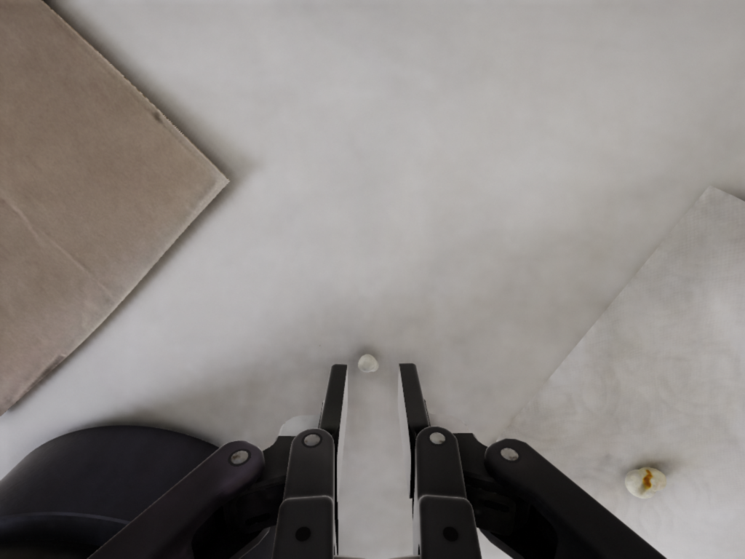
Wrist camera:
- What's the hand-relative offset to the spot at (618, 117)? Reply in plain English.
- Seen from the gripper's frame, the fingertips reach the spot at (618, 117) by moving 8.6 cm to the right, 9.8 cm up and 2.0 cm forward.
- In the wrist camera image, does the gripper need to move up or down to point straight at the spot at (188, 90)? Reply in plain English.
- In image space, the end effector points at the spot at (188, 90) after moving up.
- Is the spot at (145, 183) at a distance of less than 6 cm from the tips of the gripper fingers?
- no
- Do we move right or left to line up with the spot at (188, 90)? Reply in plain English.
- For alignment with the spot at (188, 90), the direction of travel is left.
